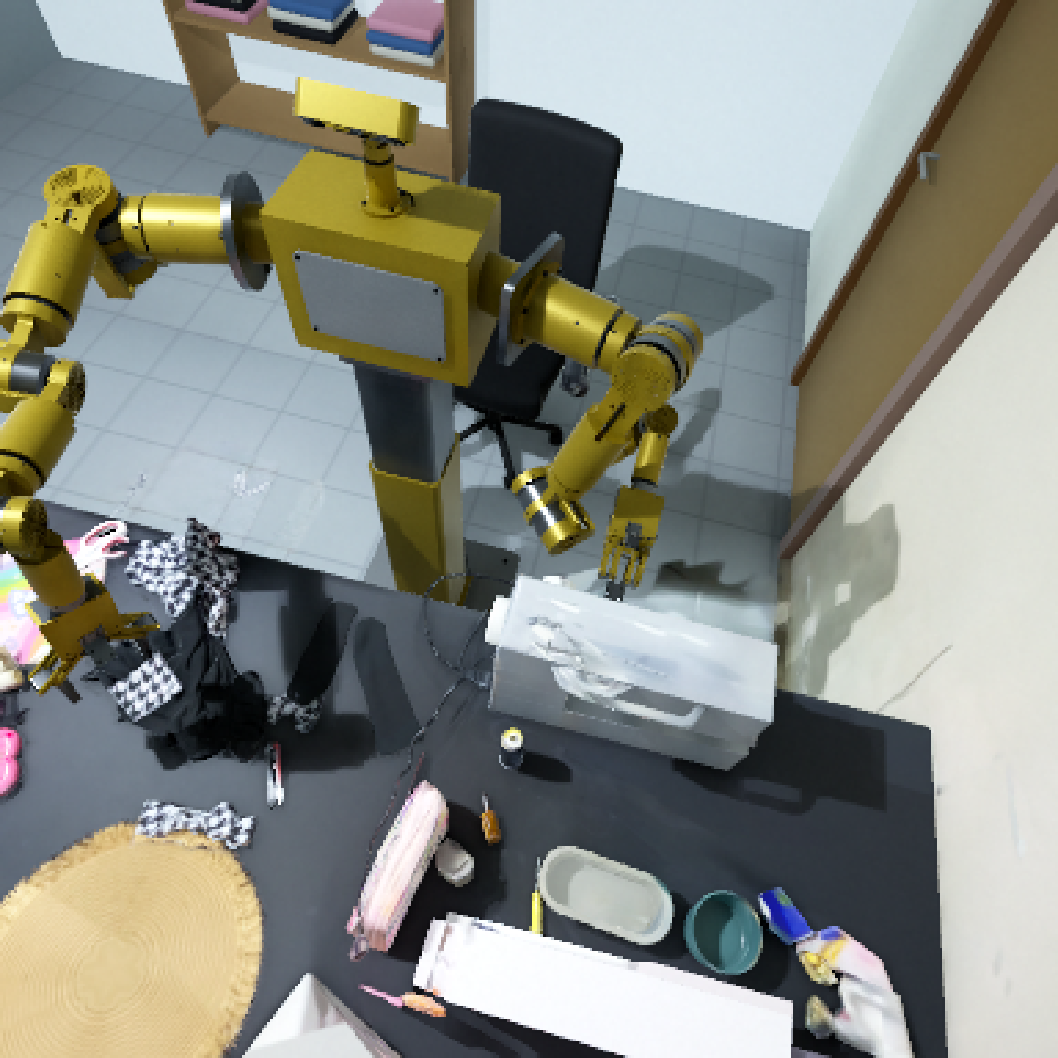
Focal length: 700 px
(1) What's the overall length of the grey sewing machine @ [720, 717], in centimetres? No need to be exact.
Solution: about 41 centimeters
